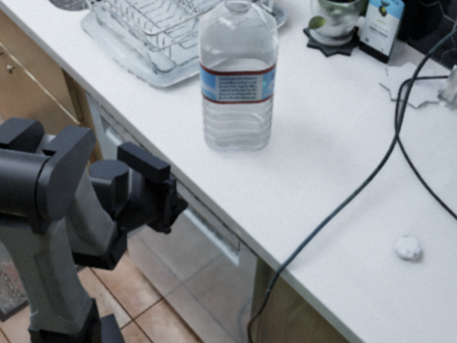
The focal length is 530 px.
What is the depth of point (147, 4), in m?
1.261
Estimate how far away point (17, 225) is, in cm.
53.7
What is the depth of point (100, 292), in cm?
191.5
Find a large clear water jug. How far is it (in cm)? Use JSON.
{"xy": [238, 53], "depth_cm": 84.8}
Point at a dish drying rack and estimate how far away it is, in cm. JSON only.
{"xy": [196, 15], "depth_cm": 106.9}
